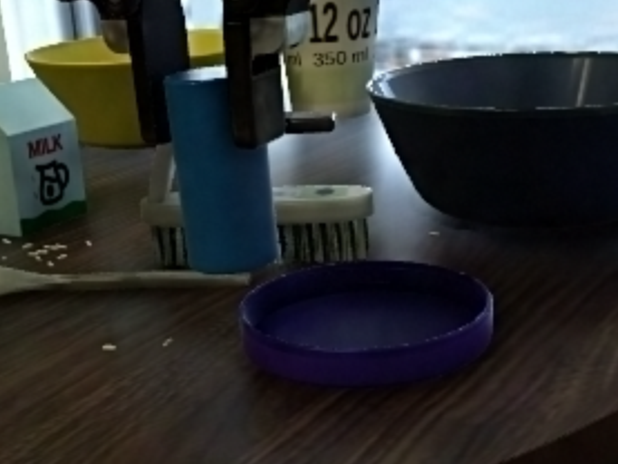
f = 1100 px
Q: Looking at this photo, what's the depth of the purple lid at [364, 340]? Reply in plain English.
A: Relative to the camera, the purple lid at [364, 340] sits at a depth of 40.4 cm.
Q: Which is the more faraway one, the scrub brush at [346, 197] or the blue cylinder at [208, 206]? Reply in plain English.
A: Of the scrub brush at [346, 197] and the blue cylinder at [208, 206], the camera is farther from the scrub brush.
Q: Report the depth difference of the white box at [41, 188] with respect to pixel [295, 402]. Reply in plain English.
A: From the camera, the white box at [41, 188] is more distant than pixel [295, 402] by 21.7 cm.
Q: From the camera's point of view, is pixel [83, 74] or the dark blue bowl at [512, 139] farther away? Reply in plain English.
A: Measured from the camera, the farther of the dark blue bowl at [512, 139] and pixel [83, 74] is pixel [83, 74].
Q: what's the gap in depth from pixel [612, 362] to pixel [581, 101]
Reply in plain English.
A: In this image, pixel [581, 101] is behind pixel [612, 362] by roughly 24.6 cm.
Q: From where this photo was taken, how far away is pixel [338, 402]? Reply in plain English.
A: In camera coordinates, pixel [338, 402] has a depth of 36.1 cm.
